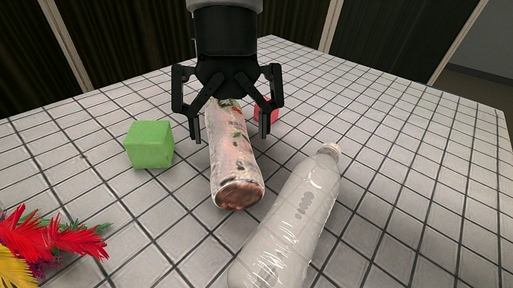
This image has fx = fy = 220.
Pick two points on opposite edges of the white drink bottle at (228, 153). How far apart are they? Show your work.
Actual size ≈ 5.6 cm
Edge pixels: (210, 155), (252, 152)
Apparent size = √((252 − 210)² + (155 − 152)²) = 42 px
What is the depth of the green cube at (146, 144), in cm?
31.5
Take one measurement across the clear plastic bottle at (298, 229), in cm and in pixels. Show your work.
Actual size ≈ 5.4 cm
Edge pixels: (269, 210), (317, 242)
Apparent size = √((317 − 269)² + (242 − 210)²) = 58 px
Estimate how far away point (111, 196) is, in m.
0.275
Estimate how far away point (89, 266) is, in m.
0.217
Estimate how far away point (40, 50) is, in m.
0.771
